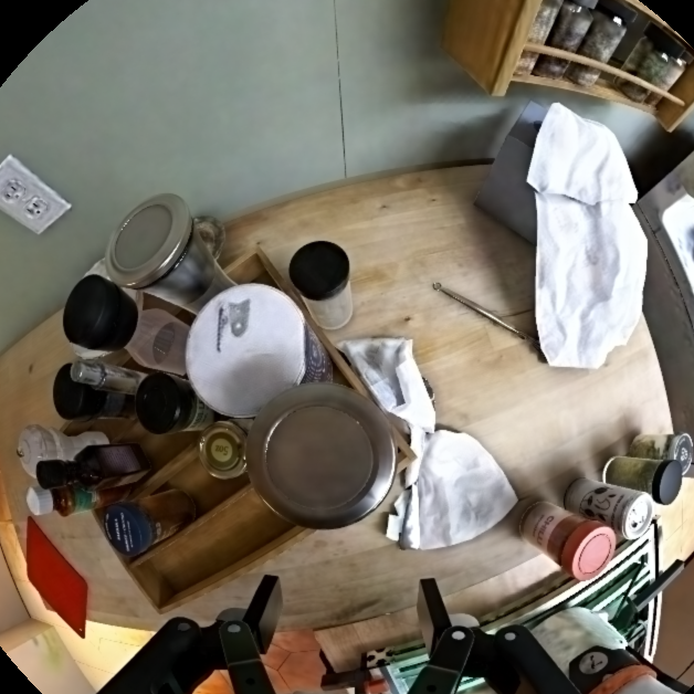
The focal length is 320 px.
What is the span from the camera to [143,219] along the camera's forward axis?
6.22 inches

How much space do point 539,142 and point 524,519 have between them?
391 millimetres

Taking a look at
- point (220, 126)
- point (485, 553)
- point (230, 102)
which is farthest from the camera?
point (485, 553)

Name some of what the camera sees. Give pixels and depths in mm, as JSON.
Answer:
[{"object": "large white cloth", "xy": [602, 242], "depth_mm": 239}, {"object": "red mat", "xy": [81, 587], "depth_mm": 275}, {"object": "small white cloth", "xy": [451, 480], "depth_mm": 299}]

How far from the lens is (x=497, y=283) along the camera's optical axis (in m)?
0.346

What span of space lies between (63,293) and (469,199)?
2.091 ft

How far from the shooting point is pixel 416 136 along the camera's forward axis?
0.336 metres

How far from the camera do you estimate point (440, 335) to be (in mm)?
336

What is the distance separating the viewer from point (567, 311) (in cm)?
28.0

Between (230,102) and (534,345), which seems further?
(534,345)

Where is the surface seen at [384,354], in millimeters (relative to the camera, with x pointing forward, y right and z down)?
(319, 38, 7)

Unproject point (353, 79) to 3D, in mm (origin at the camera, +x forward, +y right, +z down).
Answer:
(237, 2, -269)

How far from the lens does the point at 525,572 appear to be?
310mm

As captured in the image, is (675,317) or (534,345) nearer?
(534,345)

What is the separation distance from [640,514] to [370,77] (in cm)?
50.9

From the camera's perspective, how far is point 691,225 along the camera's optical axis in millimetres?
358

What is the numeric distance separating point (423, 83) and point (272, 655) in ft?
6.425

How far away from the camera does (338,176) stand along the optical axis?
0.384 meters
